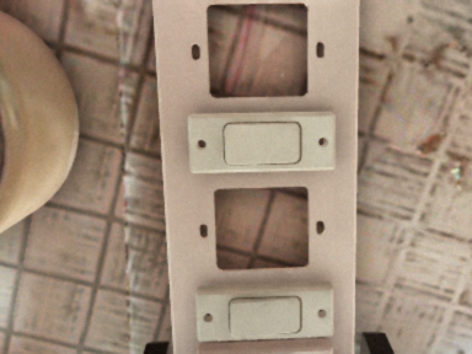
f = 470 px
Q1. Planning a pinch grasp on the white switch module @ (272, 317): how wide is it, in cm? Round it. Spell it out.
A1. two centimetres

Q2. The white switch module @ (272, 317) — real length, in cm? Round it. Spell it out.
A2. six centimetres

